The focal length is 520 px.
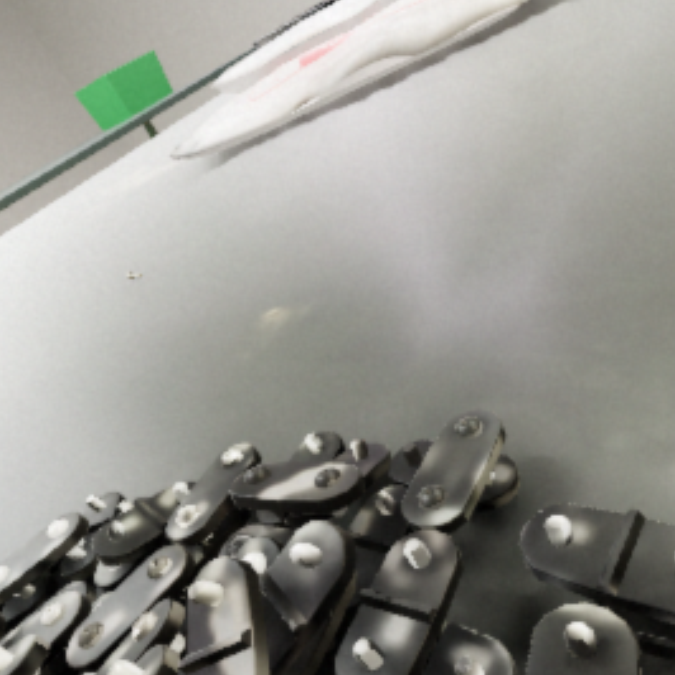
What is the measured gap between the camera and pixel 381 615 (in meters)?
0.054

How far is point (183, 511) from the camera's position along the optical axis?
87 mm

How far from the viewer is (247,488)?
0.250 ft

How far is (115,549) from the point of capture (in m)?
0.089

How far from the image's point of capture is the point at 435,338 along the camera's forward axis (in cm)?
11.9

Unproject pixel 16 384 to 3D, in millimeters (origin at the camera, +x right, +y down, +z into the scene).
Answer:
(-132, 28, 237)

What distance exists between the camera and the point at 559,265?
0.122 m

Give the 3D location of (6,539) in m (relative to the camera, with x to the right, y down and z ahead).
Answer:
(-0.082, 0.054, 0.131)

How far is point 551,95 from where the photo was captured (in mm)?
231

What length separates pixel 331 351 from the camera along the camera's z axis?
137mm

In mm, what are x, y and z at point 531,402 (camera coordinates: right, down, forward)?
(35, 13, 88)

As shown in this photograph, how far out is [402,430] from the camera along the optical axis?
0.098m
